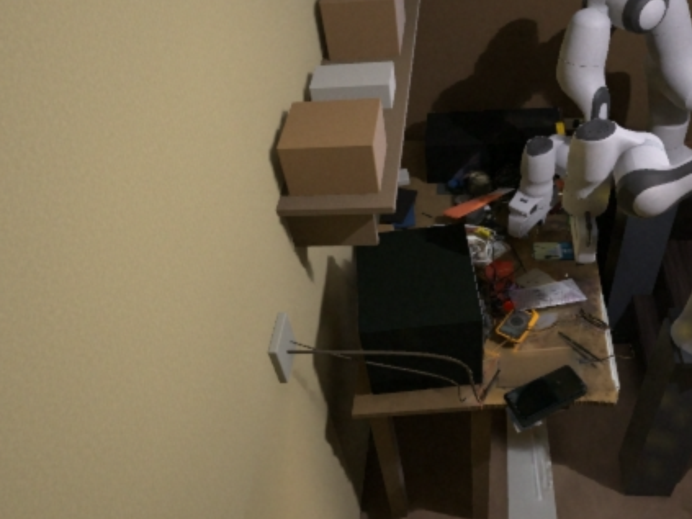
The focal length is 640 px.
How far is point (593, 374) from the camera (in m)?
1.516
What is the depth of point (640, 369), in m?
2.361
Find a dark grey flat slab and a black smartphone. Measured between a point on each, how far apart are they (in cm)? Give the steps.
Dark grey flat slab: pixel (519, 421), depth ≈ 144.4 cm
Black smartphone: pixel (532, 405), depth ≈ 145.7 cm
Difference in the image plane ≈ 4.8 cm
Depth difference = 145.7 − 144.4 = 1.3 cm
Distance = √(difference in the image plane² + depth difference²) = √(4.8² + 1.3²) = 5.0 cm
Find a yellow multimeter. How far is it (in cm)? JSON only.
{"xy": [516, 323], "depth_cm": 159.4}
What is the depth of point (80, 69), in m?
0.621
